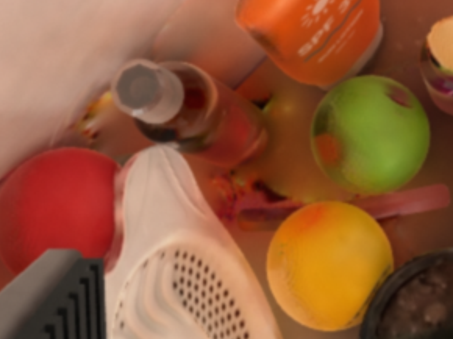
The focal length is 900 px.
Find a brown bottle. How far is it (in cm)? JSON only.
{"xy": [224, 139], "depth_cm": 48.5}
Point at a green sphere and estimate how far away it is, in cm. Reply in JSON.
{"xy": [383, 147], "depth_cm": 49.1}
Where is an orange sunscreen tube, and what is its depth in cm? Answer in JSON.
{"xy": [308, 21], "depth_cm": 43.0}
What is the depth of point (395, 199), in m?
0.537
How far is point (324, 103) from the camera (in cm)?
51.3
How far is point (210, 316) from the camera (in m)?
0.480
